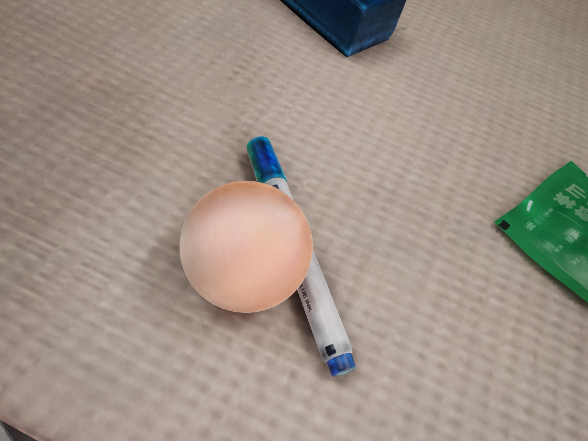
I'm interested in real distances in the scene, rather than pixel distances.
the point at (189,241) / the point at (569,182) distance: 267mm
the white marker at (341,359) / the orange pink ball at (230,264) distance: 70mm
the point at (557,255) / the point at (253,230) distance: 199mm
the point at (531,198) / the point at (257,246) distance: 209mm
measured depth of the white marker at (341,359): 214mm
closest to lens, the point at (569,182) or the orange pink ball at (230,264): the orange pink ball at (230,264)
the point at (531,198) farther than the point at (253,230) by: 117mm
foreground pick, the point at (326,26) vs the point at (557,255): the point at (557,255)
